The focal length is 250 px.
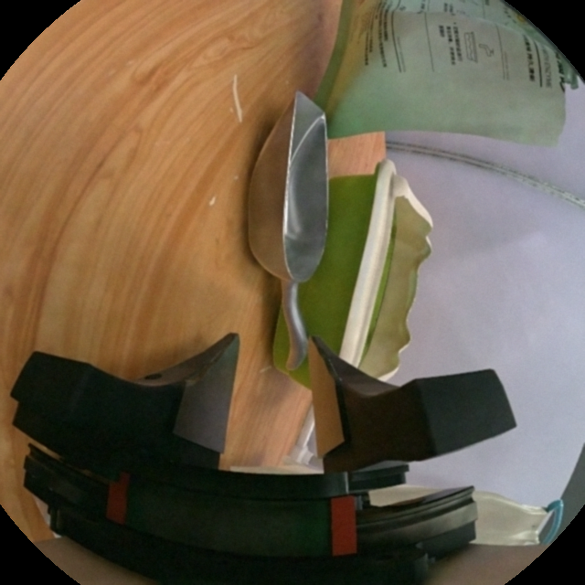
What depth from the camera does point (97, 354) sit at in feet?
0.29

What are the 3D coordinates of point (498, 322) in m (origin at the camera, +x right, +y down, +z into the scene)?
(0.556, 0.080, 0.507)

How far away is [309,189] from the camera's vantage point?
202mm

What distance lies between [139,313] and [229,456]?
209mm

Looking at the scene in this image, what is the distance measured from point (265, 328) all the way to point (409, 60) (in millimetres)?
260

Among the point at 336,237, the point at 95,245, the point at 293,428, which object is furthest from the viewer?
the point at 293,428

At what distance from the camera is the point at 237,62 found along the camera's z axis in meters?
0.11

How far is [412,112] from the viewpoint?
0.14 metres

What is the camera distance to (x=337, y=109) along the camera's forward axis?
16.2 centimetres

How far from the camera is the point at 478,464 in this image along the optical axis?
417 millimetres

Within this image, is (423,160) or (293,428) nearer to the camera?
(293,428)

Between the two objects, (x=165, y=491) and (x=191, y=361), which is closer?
(x=165, y=491)

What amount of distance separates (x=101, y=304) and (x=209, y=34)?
157mm

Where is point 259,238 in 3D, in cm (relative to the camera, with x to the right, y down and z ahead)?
(-2.2, -3.5, 15.9)

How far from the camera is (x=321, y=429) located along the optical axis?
9.5cm

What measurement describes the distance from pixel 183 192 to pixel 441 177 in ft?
2.77

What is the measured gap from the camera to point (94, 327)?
0.09 meters

